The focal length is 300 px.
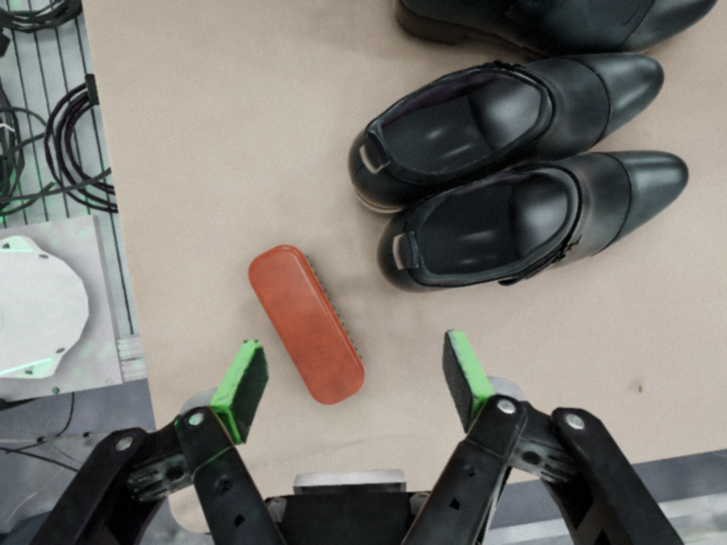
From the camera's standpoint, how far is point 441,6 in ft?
0.784

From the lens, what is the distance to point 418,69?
285 mm

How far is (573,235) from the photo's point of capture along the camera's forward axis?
20.5 centimetres

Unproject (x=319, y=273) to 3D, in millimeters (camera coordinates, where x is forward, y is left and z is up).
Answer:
(288, 42, -1)

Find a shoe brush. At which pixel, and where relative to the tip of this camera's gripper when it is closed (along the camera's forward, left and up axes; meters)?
[325,339], offset (0.094, 0.027, -0.022)

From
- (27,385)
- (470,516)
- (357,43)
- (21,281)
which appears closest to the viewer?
(470,516)

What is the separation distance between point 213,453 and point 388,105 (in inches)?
11.63

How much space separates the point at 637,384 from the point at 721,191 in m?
0.200

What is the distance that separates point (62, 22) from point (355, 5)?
43.1cm

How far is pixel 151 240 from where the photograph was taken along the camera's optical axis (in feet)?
0.941

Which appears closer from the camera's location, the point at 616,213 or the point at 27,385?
the point at 616,213

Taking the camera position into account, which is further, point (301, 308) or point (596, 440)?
point (301, 308)

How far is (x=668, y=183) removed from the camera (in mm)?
248

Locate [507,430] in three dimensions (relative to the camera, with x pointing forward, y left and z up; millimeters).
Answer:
(90, -43, -47)

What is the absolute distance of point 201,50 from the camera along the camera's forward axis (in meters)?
0.284

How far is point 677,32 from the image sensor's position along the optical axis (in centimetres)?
26.3

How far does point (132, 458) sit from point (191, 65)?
1.077ft

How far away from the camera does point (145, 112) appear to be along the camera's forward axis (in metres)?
0.285
